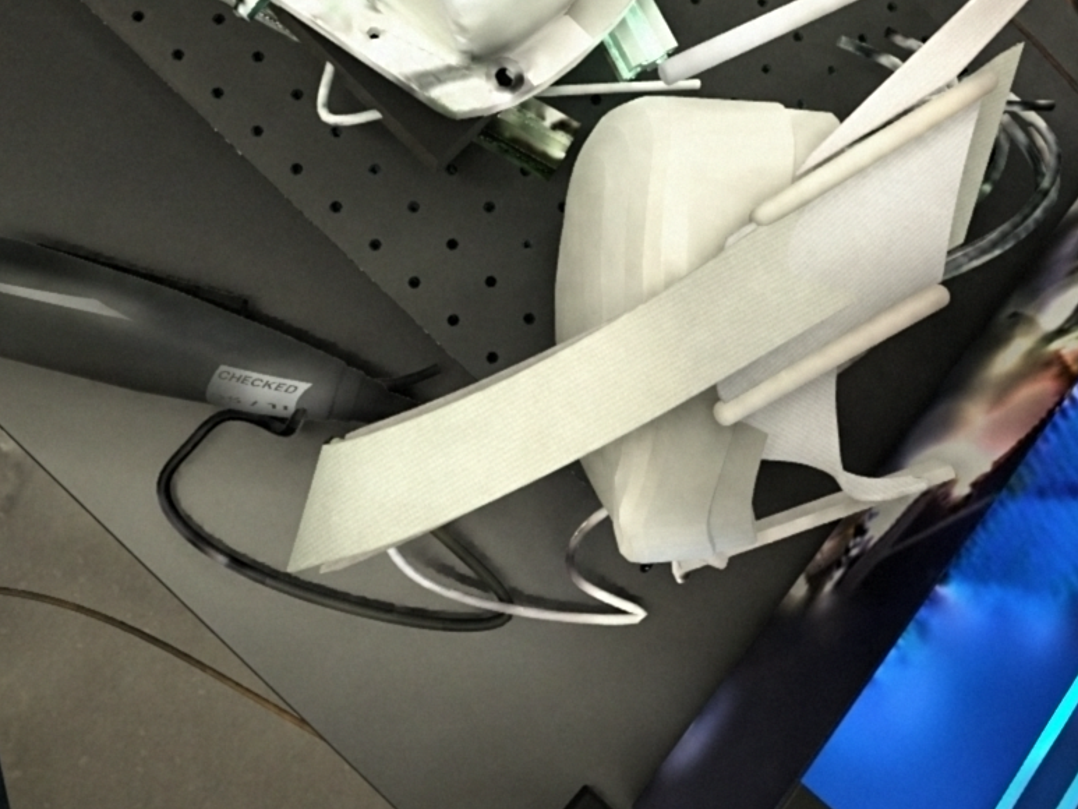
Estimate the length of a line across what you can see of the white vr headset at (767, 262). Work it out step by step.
Real size ≈ 19.5 cm
Opposite edges: (674, 56), (878, 504)
Size in the image = sqrt((878 - 674)^2 + (504 - 56)^2) = 492 px
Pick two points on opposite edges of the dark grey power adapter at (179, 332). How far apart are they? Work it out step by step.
Real size ≈ 5.3 cm
Opposite edges: (164, 395), (192, 283)
Size in the image = sqrt((192 - 164)^2 + (395 - 283)^2) = 115 px
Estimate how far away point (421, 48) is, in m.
0.347
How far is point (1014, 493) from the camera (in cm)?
33.5
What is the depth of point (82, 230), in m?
0.384
